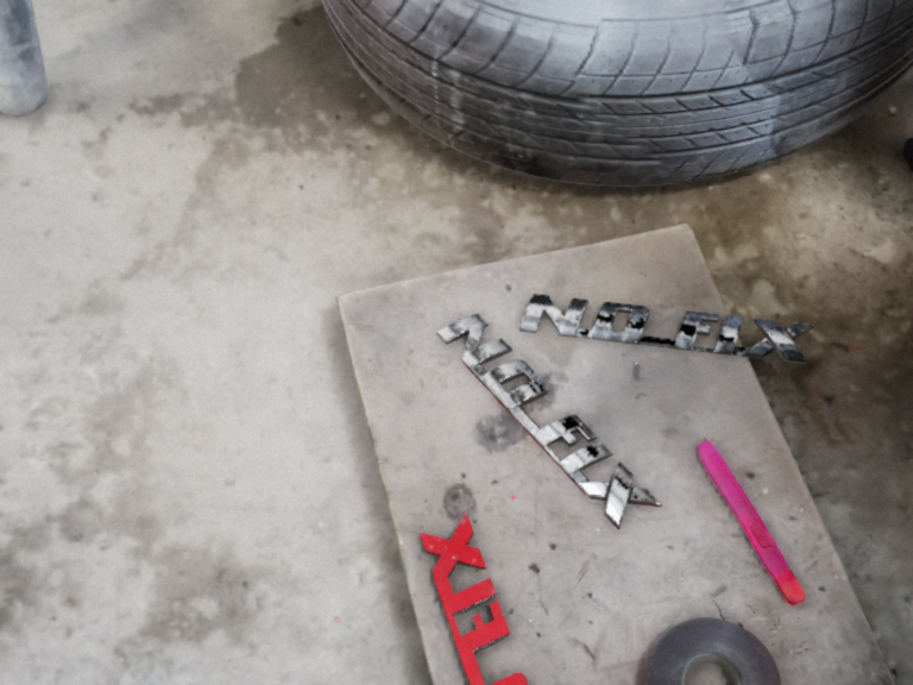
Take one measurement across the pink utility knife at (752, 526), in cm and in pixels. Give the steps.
Real span ≈ 13.7 cm
Edge pixels: (702, 442), (798, 603)
Span in the image = √((798 − 702)² + (603 − 442)²) = 187 px
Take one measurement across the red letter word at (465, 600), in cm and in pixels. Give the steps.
Real span ≈ 3.7 cm
Edge pixels: (444, 608), (495, 591)
Span in the image = √((495 − 444)² + (608 − 591)²) = 54 px
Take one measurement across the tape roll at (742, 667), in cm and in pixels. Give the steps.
Real span ≈ 7.5 cm
Edge pixels: (653, 651), (769, 651)
Span in the image = 769 − 653 = 116 px
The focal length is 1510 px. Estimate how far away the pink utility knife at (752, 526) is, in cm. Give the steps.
Distance = focal length × real span / span in the image = 1510 × 13.7 / 187 = 110.6 cm
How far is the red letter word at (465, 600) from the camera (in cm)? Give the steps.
Distance = focal length × real span / span in the image = 1510 × 3.7 / 54 = 103.5 cm
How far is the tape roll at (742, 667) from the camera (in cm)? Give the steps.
Distance = focal length × real span / span in the image = 1510 × 7.5 / 116 = 97.6 cm
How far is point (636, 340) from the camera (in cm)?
115.0
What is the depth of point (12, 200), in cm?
132.5
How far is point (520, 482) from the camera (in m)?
1.086
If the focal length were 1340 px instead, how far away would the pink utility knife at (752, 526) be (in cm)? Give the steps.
Distance = focal length × real span / span in the image = 1340 × 13.7 / 187 = 98.2 cm
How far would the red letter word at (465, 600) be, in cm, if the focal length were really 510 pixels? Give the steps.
Distance = focal length × real span / span in the image = 510 × 3.7 / 54 = 34.9 cm
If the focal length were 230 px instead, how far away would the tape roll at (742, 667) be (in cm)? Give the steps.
Distance = focal length × real span / span in the image = 230 × 7.5 / 116 = 14.9 cm
